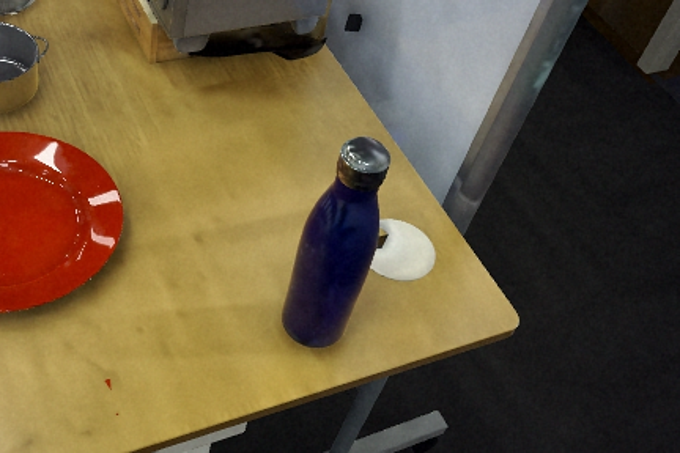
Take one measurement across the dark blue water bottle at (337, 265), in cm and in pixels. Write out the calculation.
Actual size ≈ 7.1 cm
Edges: (296, 253), (368, 275)
Size in the image = √((368 - 296)² + (275 - 253)²) = 75 px
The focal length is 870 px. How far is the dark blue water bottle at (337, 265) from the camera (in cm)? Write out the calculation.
Distance from the camera = focal length · actual size / size in the image = 870 · 7.1 / 75 = 82.4 cm
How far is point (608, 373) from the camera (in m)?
2.00
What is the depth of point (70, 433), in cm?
80.3
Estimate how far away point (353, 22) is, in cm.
126.1
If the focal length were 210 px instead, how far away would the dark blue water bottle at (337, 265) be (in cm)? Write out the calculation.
Distance from the camera = focal length · actual size / size in the image = 210 · 7.1 / 75 = 19.9 cm
